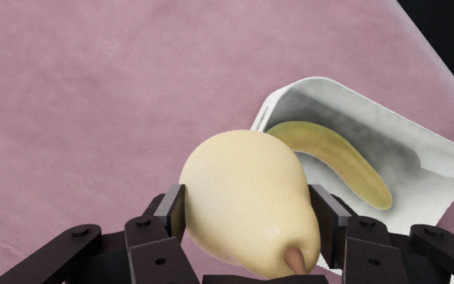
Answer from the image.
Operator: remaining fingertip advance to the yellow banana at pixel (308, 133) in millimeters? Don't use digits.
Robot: One hundred seventy-one millimetres.
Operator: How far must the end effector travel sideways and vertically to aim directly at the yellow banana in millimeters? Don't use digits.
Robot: Right: eighty-five millimetres, up: nine millimetres.
